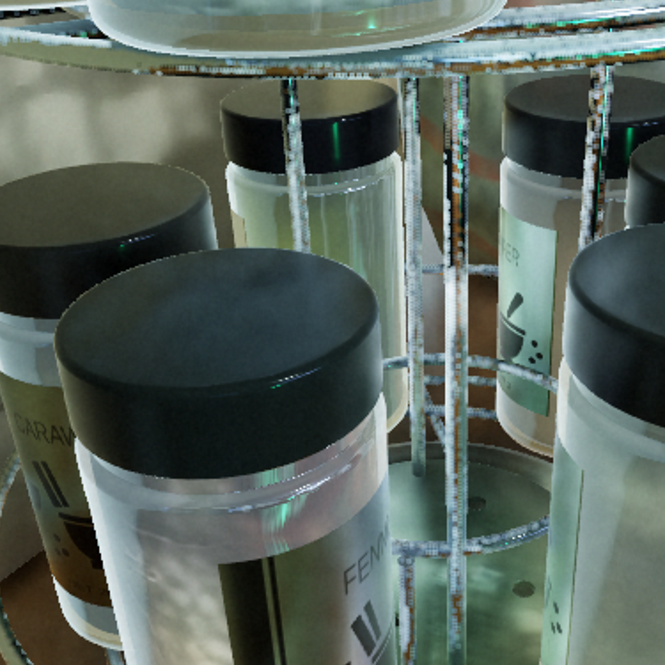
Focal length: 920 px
Q: Check whether the distance from the camera to the point at (6, 297) is below 10 inches. (yes/no)
A: Yes
Q: Which lies at a shorter distance from the camera: the point at (46, 151) or the point at (94, 573)?
A: The point at (94, 573)
Q: Does the point at (71, 187) sit beyond the 17 inches mark from the camera? (yes/no)
A: No
Q: Tell me the distance from the viewpoint to the point at (373, 321).
A: 4.7 inches
Q: Tell me the distance from the viewpoint to the point at (318, 275).
A: 5.2 inches
Q: How far into the scene is the point at (187, 295), counting from the camera?
A: 5.0 inches
Q: I need the actual distance from the point at (6, 297) to the point at (94, 573), not the on-screen one.
A: 2.3 inches
Q: Give me the direct distance from the point at (373, 321) to the point at (187, 295).
A: 1.1 inches
